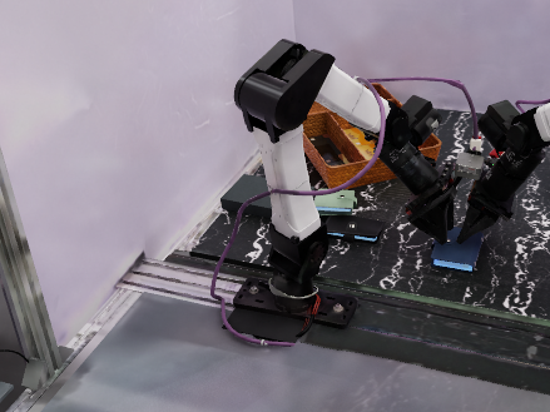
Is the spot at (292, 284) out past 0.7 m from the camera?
Yep

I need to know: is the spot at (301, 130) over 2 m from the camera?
Nope

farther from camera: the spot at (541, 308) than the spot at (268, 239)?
Nope

